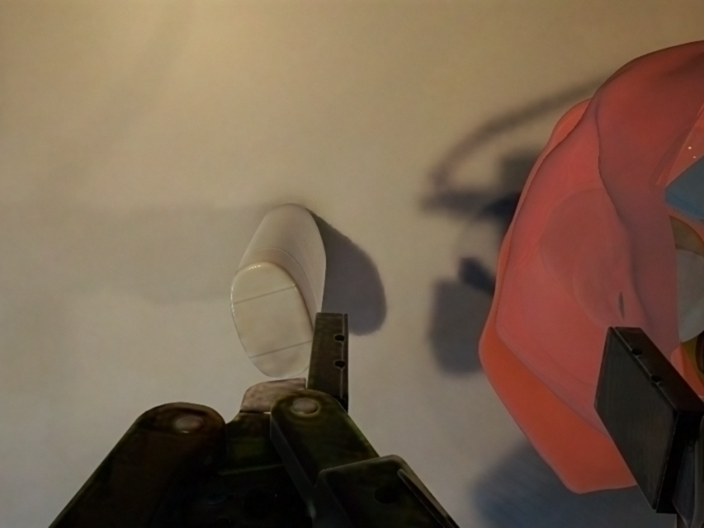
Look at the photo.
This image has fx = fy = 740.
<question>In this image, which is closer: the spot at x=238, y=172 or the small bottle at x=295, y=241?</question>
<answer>small bottle at x=295, y=241</answer>
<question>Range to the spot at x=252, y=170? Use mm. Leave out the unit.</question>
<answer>370</answer>
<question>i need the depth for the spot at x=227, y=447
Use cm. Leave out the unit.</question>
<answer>11.8</answer>
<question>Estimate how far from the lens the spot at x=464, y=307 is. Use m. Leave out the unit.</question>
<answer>0.389</answer>
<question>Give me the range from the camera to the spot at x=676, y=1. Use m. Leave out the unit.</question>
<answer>0.350</answer>
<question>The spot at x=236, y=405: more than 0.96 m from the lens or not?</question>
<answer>No.</answer>
